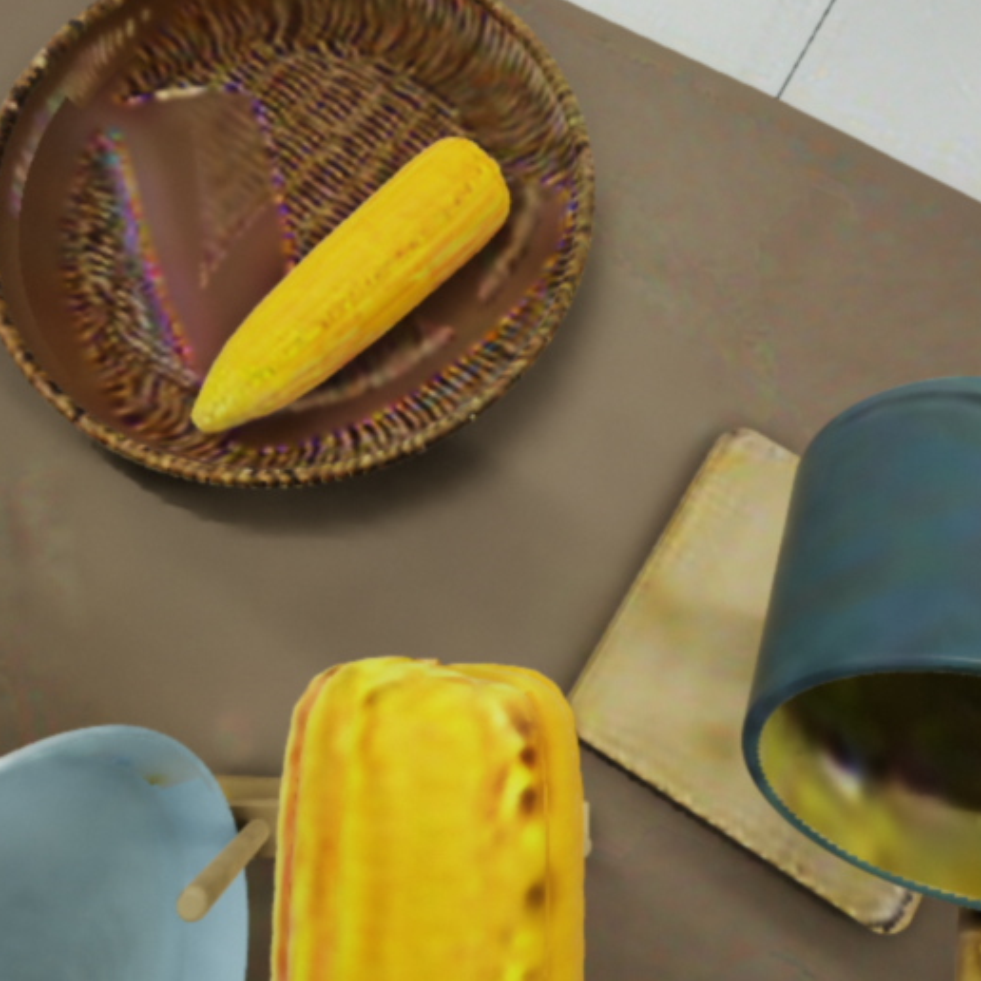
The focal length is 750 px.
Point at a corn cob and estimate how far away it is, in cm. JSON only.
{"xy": [405, 848], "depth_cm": 10.3}
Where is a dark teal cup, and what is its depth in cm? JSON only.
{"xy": [907, 592], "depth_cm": 13.7}
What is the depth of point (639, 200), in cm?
39.0
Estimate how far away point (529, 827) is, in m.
0.107
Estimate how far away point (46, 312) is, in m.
0.348
